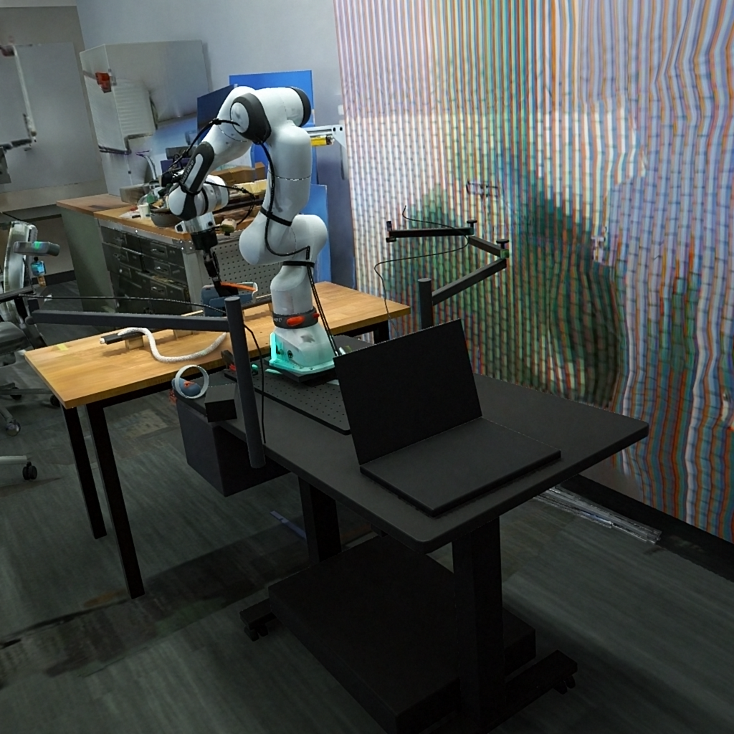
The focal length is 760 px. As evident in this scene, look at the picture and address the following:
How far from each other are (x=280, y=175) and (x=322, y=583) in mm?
1129

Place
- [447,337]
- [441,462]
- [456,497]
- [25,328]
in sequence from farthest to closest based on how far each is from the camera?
[25,328], [447,337], [441,462], [456,497]

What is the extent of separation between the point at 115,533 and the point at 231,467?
0.634 m

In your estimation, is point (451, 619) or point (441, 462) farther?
point (451, 619)

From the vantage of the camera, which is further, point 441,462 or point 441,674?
point 441,674

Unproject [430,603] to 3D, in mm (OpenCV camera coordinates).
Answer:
(170, 633, 2028)

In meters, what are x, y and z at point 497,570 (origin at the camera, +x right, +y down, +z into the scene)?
(0.283, 0.439, 1.636)

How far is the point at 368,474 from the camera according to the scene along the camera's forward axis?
1.534m

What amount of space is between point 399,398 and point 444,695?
718mm

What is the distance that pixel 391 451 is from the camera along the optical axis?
1595 millimetres

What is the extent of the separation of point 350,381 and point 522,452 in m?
0.382

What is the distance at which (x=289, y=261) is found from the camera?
2.050m

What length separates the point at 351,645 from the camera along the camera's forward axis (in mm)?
1902

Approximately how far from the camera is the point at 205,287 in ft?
7.682

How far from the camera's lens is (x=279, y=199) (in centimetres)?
190.4

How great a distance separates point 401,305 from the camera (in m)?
2.722

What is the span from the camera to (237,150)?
199.2 cm
